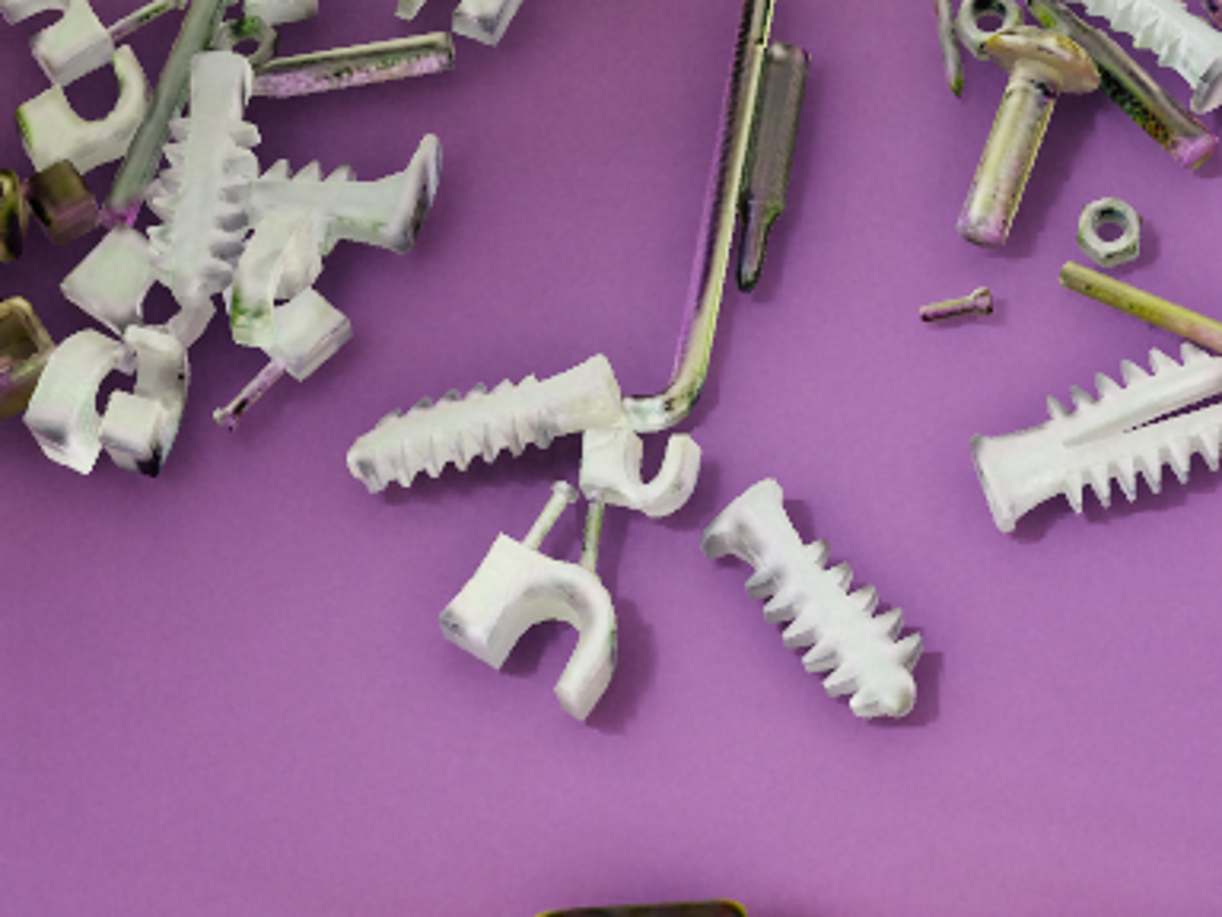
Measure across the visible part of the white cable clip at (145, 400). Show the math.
True size ≈ 1.5 cm
Endpoints: (127, 468), (164, 334)
Apparent size = √((164 − 127)² + (468 − 334)²) = 139 px
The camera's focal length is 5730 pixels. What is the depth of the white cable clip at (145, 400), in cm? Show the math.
Distance = focal length × true size ÷ apparent size = 5730 × 1.5 ÷ 139 = 61.8 cm
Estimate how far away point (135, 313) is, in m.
0.64
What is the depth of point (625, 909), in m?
0.59
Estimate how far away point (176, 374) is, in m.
0.63
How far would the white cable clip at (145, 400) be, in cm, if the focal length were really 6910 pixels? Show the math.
Distance = focal length × true size ÷ apparent size = 6910 × 1.5 ÷ 139 = 74.6 cm
